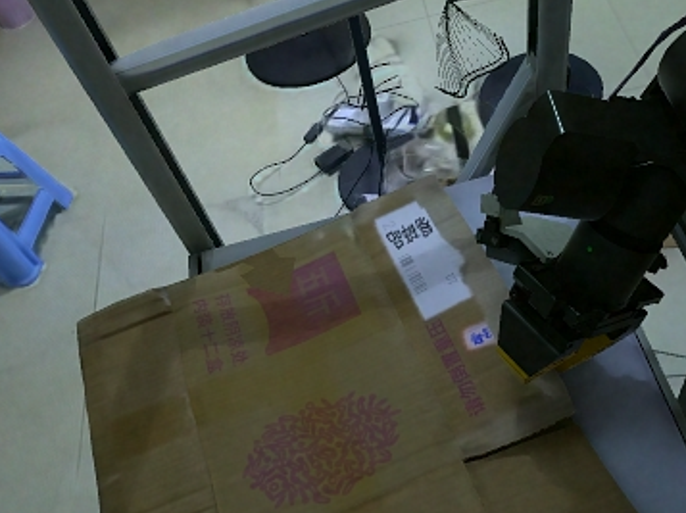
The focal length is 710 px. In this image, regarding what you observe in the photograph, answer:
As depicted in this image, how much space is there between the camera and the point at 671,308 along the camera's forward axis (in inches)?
57.81

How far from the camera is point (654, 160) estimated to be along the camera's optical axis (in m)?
0.41

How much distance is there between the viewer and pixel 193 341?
26.57 inches

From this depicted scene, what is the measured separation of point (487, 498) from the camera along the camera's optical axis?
532mm

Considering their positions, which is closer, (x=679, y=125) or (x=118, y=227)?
(x=679, y=125)

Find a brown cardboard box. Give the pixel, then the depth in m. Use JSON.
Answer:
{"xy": [250, 467], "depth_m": 0.585}

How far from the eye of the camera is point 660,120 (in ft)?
1.43

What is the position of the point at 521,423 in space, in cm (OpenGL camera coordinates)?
(14.2, -13.3, -55.0)

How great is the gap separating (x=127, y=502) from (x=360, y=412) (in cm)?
21.3

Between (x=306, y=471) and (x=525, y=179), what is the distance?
30.1 cm

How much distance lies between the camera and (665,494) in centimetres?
51.5

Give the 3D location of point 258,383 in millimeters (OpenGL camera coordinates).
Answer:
(-76, -115, -637)

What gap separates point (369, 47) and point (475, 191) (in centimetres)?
157.1

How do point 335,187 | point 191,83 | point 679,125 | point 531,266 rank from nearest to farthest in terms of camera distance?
point 679,125 → point 531,266 → point 335,187 → point 191,83

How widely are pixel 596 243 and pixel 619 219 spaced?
0.02 meters

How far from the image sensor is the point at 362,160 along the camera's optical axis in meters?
1.88

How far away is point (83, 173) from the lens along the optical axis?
2.13 metres

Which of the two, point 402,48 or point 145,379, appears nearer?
point 145,379
